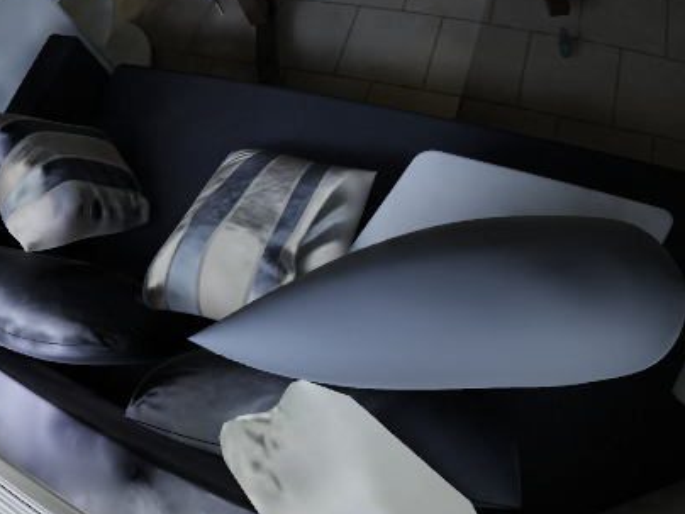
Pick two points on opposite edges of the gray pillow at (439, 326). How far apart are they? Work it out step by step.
True size: about 18.0 cm
Endpoints: (436, 225), (441, 388)
Size in the image = sqrt((441 - 436)^2 + (388 - 225)^2) = 163 px
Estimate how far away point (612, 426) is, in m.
1.021
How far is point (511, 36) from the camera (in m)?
1.912
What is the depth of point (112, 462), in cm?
85.4
